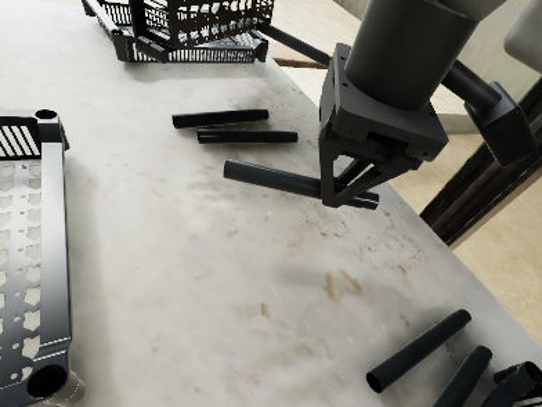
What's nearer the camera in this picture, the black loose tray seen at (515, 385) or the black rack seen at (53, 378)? Measured from the camera, the closer of the black loose tray seen at (515, 385) and the black rack seen at (53, 378) is the black rack.
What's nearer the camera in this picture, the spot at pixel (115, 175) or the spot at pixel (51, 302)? Measured from the camera, the closer of the spot at pixel (115, 175) and the spot at pixel (51, 302) is the spot at pixel (51, 302).
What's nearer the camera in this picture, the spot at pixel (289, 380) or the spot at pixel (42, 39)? Measured from the camera, the closer of the spot at pixel (289, 380) and the spot at pixel (42, 39) is the spot at pixel (289, 380).
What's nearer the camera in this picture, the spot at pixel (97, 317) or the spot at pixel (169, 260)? Measured from the camera, the closer of the spot at pixel (97, 317) and the spot at pixel (169, 260) is the spot at pixel (97, 317).
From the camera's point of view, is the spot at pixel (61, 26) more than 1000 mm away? No.
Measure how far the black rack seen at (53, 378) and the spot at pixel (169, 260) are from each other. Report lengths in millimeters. A straight line from the black rack seen at (53, 378) to the spot at pixel (169, 260) would be 113 mm long.
